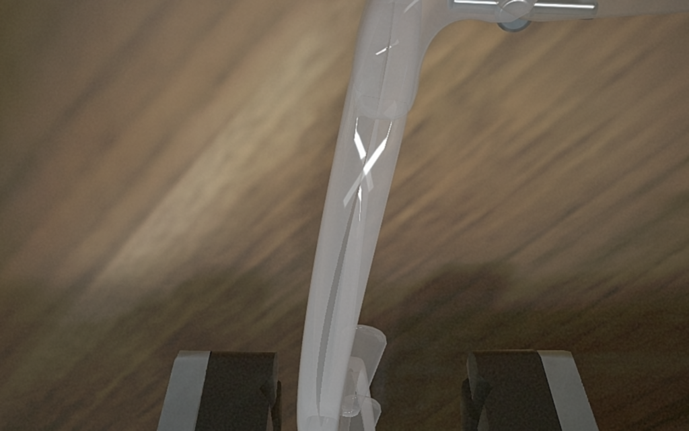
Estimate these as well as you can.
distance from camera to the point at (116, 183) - 10.5 centimetres
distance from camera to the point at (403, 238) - 11.3 centimetres
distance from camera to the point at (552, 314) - 12.7 centimetres
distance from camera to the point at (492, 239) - 11.3 centimetres
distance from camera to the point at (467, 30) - 8.8 centimetres
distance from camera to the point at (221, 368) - 9.1 centimetres
